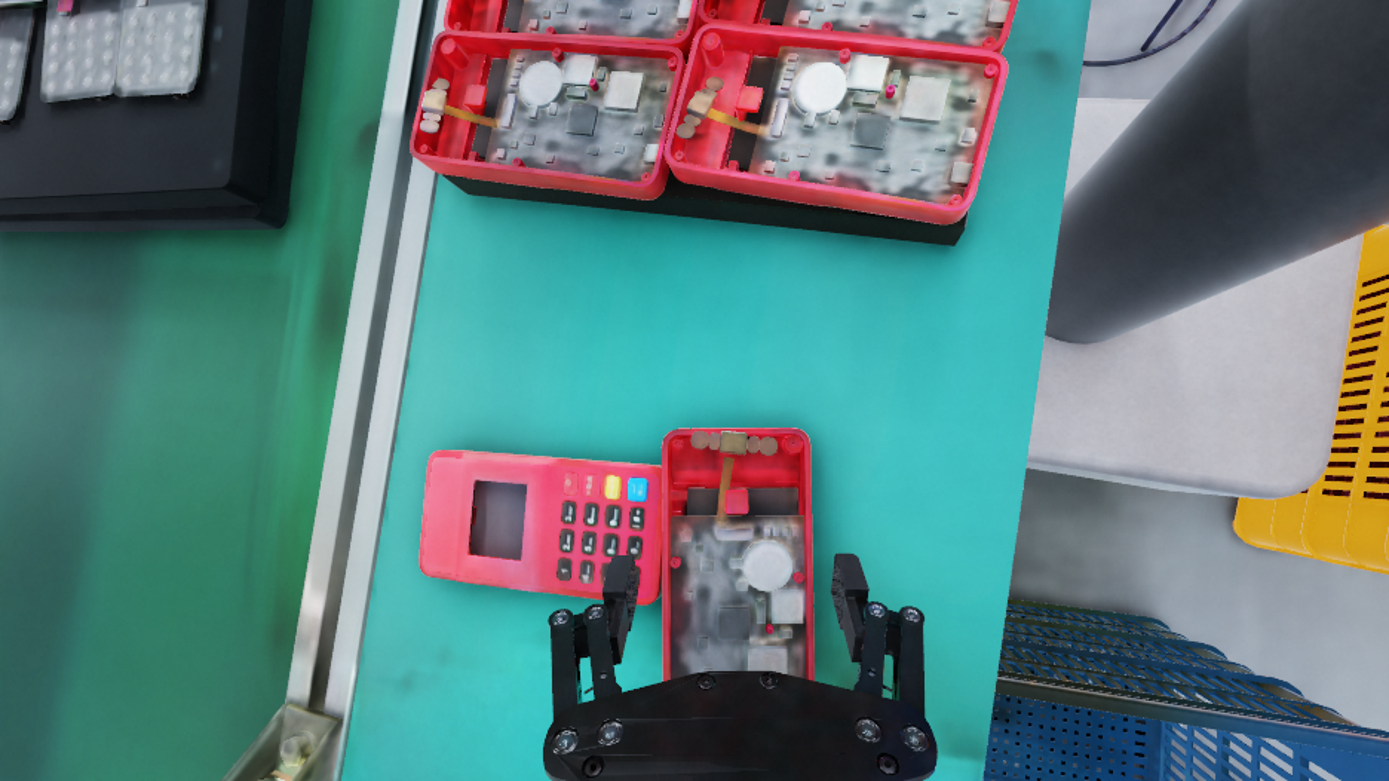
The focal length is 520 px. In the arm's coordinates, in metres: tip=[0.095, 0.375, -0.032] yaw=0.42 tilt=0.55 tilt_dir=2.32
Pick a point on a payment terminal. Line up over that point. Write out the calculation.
Payment terminal: pixel (736, 599)
Where the gripper would land: (747, 559)
Gap right in the picture ≈ -0.006 m
Gap up in the picture ≈ -0.017 m
Picture right, in the arm's axes = (cos(yaw), sin(yaw)) = (cos(0.42), sin(0.42)) = (0.913, 0.408)
Picture up, in the arm's axes = (-sin(yaw), cos(yaw)) = (-0.408, 0.913)
Move = gap right × picture right + gap up × picture up = -0.006 × (0.913, 0.408) + (-0.017) × (-0.408, 0.913) = (0.001, -0.018) m
Goal = tip + move = (0.095, 0.375) + (0.001, -0.018) = (0.096, 0.357) m
Length of the move = √(0.001² + (-0.018)²) = 0.018 m
Lined up to begin with (within 0.02 m)? 0.018 < 0.02, so yes
